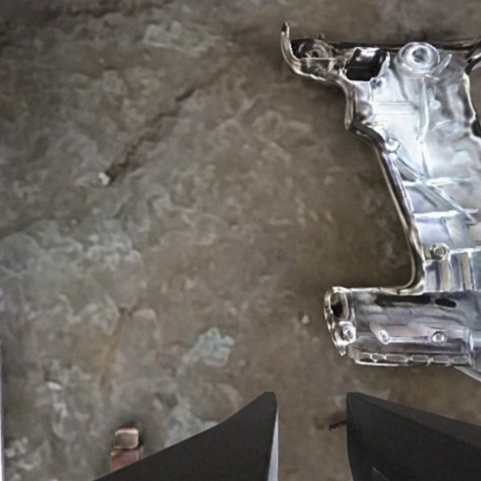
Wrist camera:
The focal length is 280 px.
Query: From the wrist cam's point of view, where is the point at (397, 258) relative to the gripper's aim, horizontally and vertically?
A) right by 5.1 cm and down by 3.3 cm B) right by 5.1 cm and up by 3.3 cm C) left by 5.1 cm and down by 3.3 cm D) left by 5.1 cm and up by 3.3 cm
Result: B)
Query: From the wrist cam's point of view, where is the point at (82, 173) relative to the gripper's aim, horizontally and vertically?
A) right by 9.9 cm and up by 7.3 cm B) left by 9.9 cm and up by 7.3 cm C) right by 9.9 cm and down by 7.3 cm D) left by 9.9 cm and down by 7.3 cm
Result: B)
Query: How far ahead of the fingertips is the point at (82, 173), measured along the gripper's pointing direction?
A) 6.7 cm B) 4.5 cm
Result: A)
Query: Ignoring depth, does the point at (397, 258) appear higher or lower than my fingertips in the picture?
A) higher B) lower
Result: A)
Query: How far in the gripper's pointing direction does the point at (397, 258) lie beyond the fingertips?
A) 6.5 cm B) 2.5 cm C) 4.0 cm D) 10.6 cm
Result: A)
